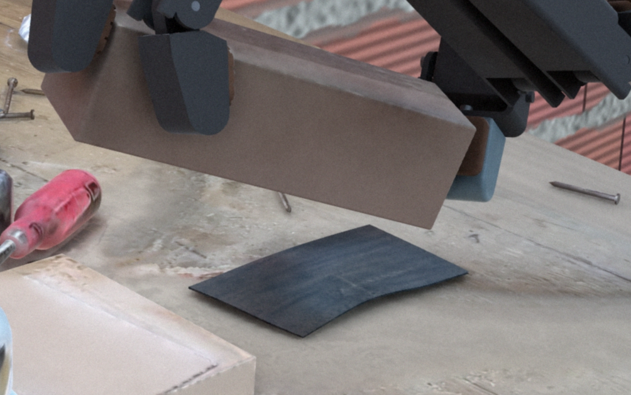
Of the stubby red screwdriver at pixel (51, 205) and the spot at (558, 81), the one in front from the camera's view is the spot at (558, 81).
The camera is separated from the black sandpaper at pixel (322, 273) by 79.1 cm.
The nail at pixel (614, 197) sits 89.8 cm from the camera.
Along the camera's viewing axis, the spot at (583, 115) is 218.5 cm out.
